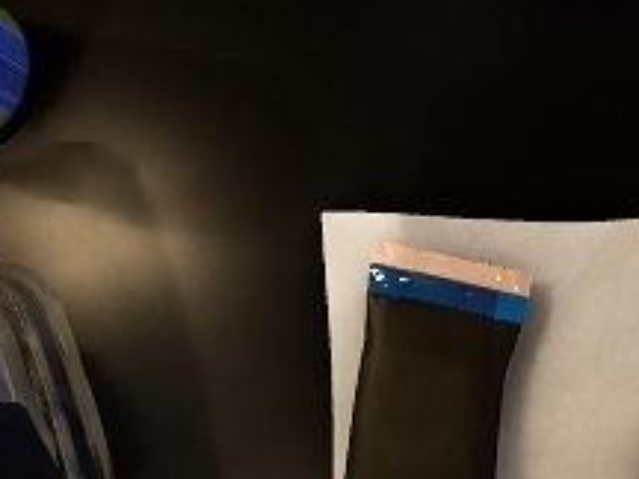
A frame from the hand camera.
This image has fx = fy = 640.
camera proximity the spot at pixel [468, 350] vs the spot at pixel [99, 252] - The spot at pixel [468, 350]
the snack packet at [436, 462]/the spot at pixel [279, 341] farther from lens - The spot at pixel [279, 341]
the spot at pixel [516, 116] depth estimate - 19.5 centimetres
